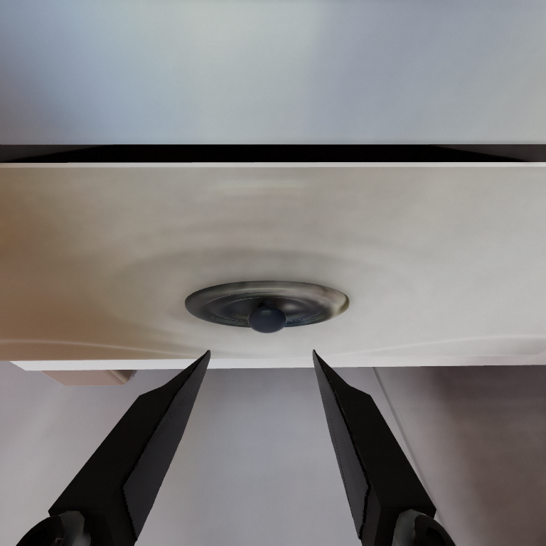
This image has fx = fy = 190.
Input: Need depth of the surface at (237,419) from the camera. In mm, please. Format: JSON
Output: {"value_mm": 244}
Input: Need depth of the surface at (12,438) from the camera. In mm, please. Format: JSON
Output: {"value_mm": 229}
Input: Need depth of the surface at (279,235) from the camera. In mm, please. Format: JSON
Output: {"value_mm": 104}
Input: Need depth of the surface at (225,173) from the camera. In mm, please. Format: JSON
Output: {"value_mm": 87}
